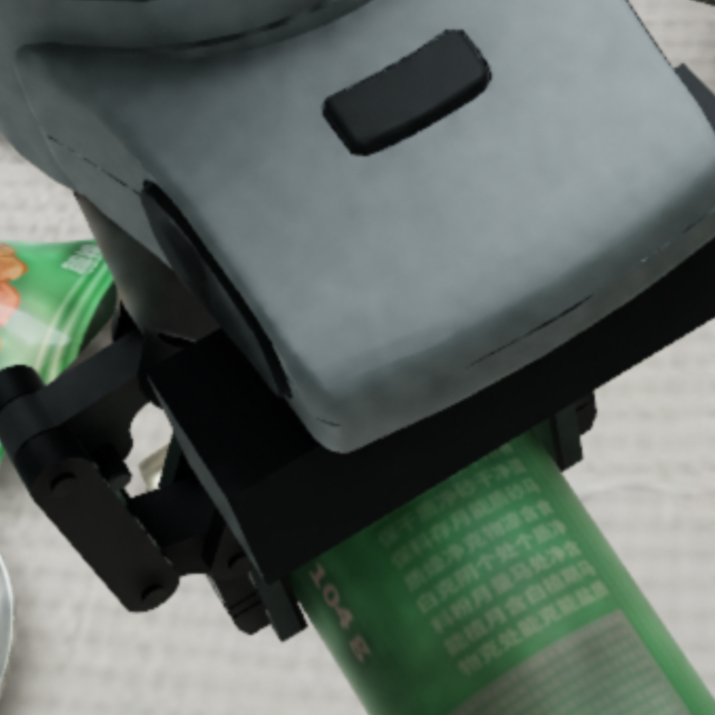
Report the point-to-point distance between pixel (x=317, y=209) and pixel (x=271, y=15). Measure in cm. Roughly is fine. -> 3 cm
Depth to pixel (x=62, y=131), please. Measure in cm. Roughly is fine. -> 27 cm
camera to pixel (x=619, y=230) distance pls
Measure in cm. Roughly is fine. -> 25 cm
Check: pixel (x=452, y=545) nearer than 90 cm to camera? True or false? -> True
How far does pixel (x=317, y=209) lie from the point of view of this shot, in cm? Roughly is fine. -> 25 cm
